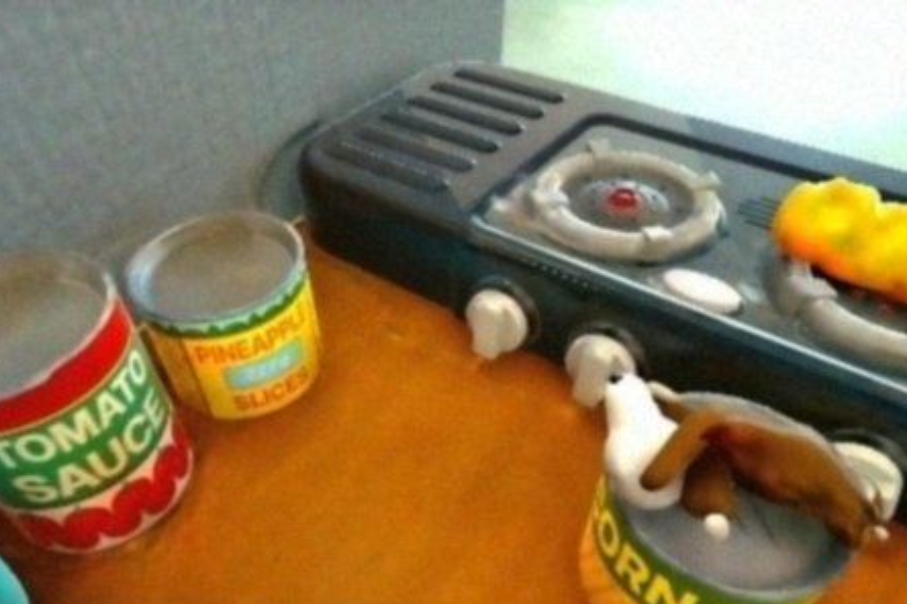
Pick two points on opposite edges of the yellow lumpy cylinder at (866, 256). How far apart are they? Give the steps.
Physical size ≈ 3.2 cm
Opposite edges: (856, 285), (886, 204)
Size in pixels = √((886 − 856)² + (285 − 204)²) = 86 px
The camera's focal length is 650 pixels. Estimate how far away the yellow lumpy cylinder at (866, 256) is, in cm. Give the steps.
Depth = focal length × physical size ÷ size in pixels = 650 × 3.2 ÷ 86 = 24.2 cm
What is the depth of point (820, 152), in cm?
32.6
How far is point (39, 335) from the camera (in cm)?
19.7
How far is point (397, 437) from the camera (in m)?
0.264
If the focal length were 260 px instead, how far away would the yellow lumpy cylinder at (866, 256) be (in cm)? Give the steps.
Depth = focal length × physical size ÷ size in pixels = 260 × 3.2 ÷ 86 = 9.7 cm
